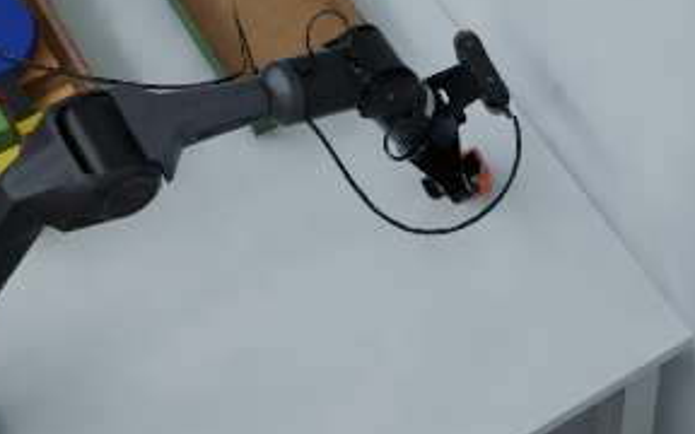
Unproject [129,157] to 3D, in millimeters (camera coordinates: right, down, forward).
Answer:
(-173, -47, 1787)

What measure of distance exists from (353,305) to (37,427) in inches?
12.21

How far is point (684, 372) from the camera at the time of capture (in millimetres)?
2147

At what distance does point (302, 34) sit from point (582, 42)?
404mm

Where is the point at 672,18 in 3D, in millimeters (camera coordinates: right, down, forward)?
(254, -155, 1733)

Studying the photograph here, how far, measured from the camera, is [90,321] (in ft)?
6.940

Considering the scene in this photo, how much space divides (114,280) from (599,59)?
20.65 inches

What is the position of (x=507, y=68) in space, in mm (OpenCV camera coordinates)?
(156, -144, 2169)

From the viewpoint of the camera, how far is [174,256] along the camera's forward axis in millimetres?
2144

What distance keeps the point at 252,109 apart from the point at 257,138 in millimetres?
354

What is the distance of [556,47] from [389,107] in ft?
0.606

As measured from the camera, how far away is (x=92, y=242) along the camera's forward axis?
2158mm

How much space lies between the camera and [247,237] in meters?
2.149

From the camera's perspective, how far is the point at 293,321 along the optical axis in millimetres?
2100

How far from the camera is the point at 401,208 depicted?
84.76 inches

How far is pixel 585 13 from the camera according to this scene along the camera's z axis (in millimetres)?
1901

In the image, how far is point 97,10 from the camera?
2293 mm
